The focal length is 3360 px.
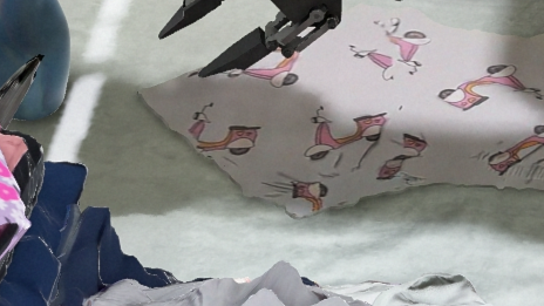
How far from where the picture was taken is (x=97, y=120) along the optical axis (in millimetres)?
2821

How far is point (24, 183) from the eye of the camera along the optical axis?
238.2cm

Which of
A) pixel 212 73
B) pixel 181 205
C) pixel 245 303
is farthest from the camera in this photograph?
pixel 181 205

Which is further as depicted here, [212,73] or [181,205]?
[181,205]

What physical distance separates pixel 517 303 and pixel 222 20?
44.7cm

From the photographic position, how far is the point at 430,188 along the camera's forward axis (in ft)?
8.97

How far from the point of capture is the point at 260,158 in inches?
108.89

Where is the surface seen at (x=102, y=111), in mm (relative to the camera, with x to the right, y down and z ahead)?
(-143, -35, 2830)

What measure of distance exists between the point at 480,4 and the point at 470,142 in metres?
0.20

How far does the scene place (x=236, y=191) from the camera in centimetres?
273.9

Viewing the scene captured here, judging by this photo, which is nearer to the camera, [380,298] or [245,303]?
[245,303]

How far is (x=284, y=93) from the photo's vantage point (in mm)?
2834

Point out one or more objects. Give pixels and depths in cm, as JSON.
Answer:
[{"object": "pale pink printed garment", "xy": [286, 131], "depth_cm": 279.3}]

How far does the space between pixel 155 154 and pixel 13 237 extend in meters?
0.47

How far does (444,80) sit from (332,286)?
29.0 centimetres

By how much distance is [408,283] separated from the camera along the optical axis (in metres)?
2.58

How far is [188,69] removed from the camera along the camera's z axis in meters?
2.87

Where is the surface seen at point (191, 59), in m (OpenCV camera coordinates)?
(-0.069, -0.080, 2.880)
